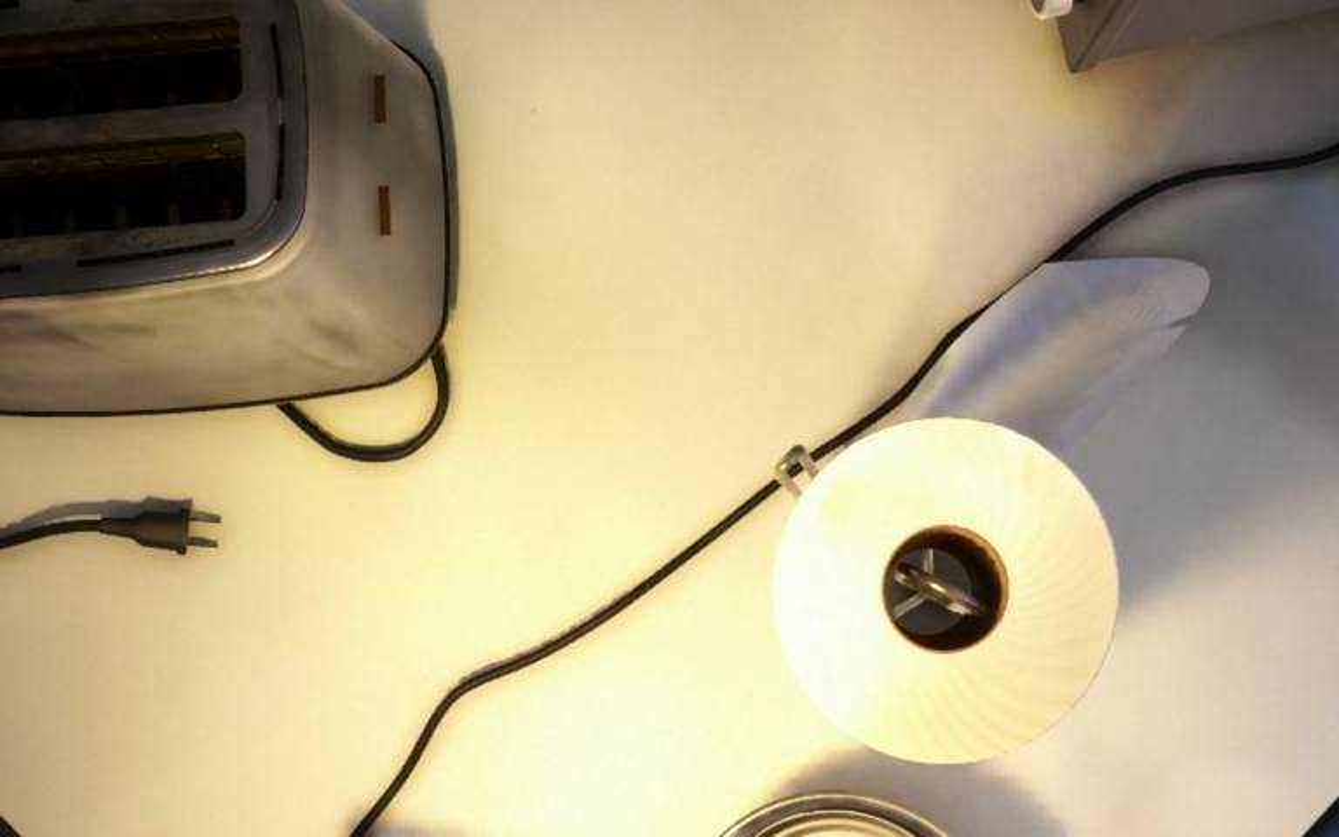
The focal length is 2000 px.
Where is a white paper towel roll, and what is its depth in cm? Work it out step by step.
Location: (902, 489)
Edges: (839, 453), (1108, 527)
Size in the image = √((1108 - 839)² + (527 - 453)²) = 279 px
Real size ≈ 9.1 cm
Distance from the camera = focal length · real size / size in the image = 2000 · 9.1 / 279 = 65.2 cm
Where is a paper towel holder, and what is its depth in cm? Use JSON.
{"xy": [938, 588], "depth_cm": 66.2}
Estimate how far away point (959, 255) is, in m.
0.952
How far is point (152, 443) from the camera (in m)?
0.987
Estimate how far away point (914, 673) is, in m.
0.652
